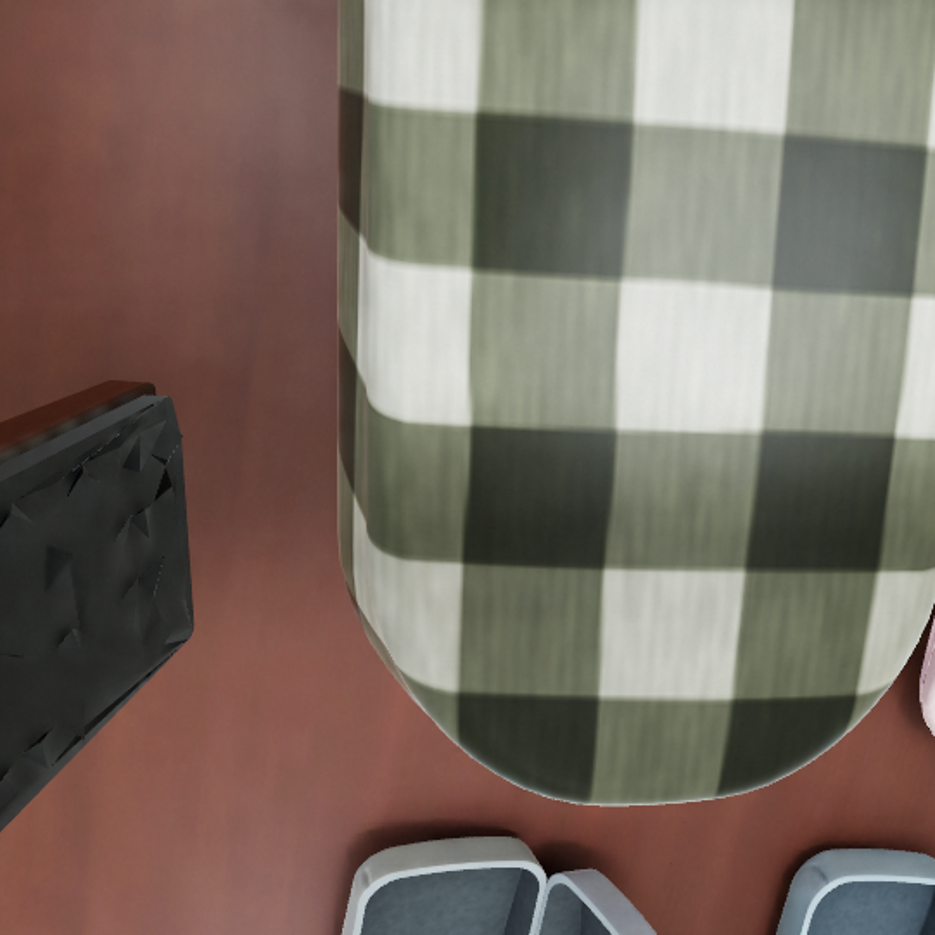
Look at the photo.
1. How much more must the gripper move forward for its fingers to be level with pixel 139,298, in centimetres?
18.2 cm.
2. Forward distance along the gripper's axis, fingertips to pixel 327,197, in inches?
7.7 in.
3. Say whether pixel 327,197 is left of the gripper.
Yep.
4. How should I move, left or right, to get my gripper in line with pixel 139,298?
Left.
